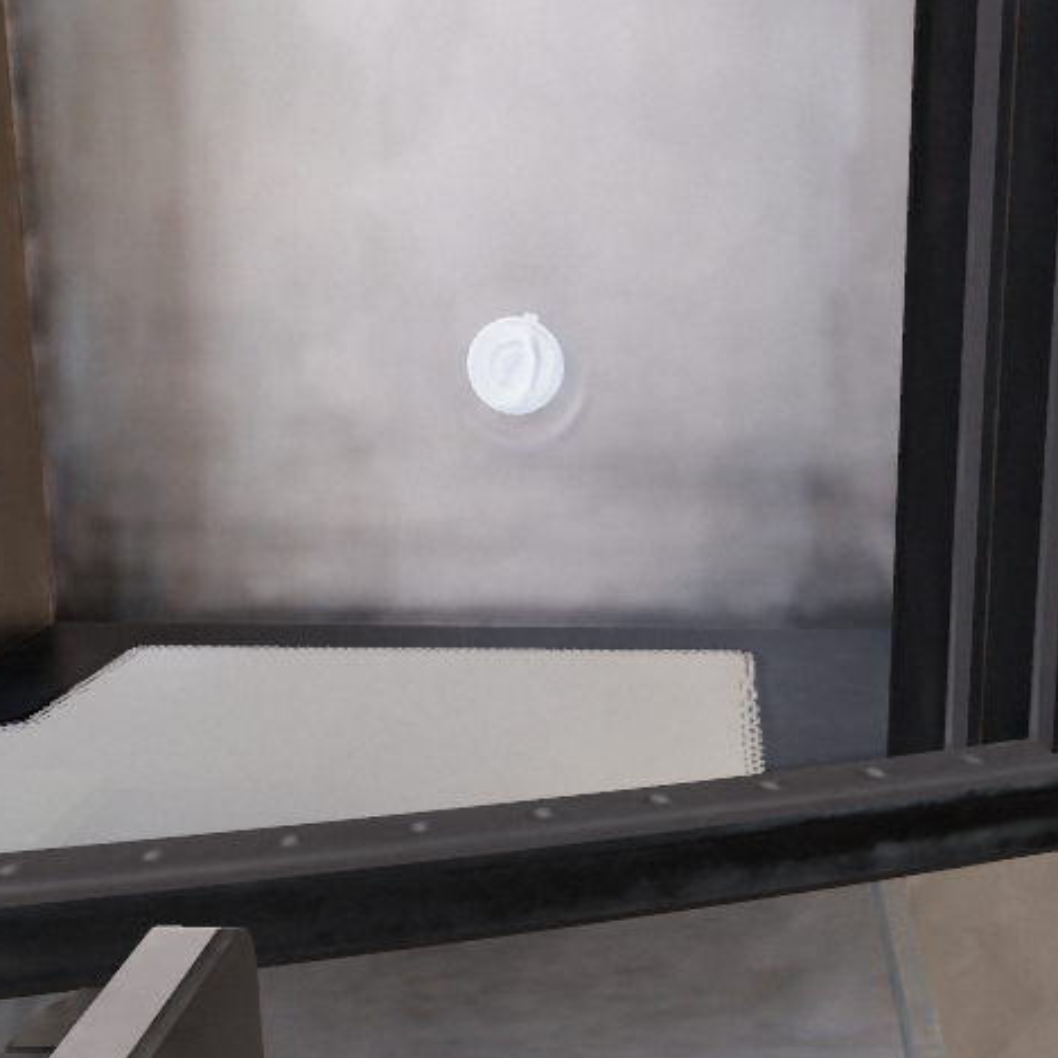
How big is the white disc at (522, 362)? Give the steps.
Physical size ~ 3.0 cm
Edge pixels: (471, 380), (561, 350)
Apparent size = sqrt((561 - 471)**2 + (380 - 350)**2) = 95 px
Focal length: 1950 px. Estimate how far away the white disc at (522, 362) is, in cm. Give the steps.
Distance = focal length * physical size / apparent size = 1950 * 3.0 / 95 = 61.6 cm
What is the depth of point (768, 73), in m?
0.591
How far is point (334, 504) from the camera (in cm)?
62.7
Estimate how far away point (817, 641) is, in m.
0.621
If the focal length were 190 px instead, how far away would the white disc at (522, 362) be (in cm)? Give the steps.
Distance = focal length * physical size / apparent size = 190 * 3.0 / 95 = 6.0 cm
